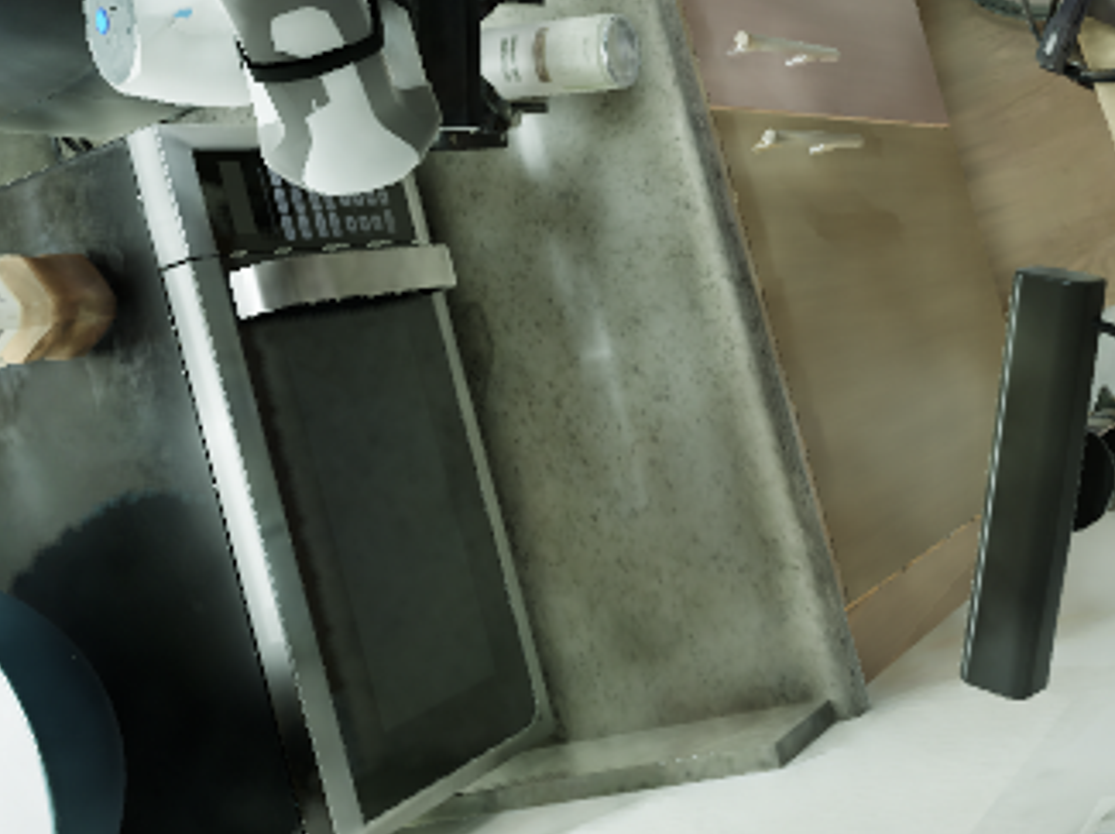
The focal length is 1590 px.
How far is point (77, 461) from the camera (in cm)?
105.2
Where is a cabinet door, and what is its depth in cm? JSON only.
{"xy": [921, 447], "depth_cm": 149.1}
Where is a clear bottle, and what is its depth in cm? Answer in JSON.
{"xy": [5, 296], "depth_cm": 94.3}
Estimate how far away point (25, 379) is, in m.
1.065
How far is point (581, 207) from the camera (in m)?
1.198
